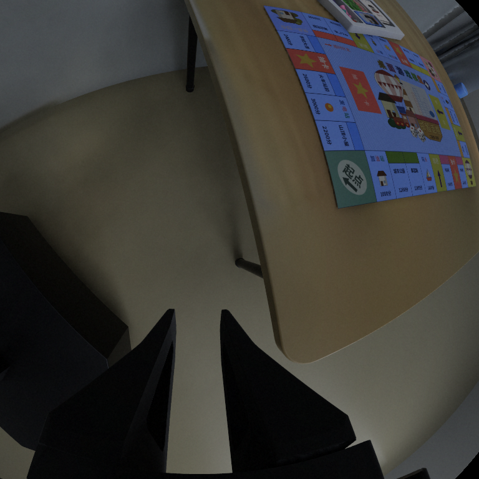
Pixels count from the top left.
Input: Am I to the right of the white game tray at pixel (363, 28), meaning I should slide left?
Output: nope
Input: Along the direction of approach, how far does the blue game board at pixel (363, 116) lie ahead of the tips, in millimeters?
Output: 162 millimeters
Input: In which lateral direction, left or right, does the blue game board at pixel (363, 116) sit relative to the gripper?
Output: right
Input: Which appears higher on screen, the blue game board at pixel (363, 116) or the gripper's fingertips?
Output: the blue game board at pixel (363, 116)
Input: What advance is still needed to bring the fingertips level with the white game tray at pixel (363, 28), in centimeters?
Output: 23.2 centimeters
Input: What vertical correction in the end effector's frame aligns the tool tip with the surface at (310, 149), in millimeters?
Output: up 69 millimeters
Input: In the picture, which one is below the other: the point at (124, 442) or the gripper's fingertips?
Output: the point at (124, 442)
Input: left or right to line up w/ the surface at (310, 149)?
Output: right
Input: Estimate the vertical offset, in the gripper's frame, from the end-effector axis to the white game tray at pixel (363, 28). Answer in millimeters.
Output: up 280 millimeters
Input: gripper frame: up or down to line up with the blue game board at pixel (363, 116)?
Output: up
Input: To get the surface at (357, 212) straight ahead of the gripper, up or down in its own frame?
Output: up
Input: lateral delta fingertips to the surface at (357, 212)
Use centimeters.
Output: right 15.8 centimeters
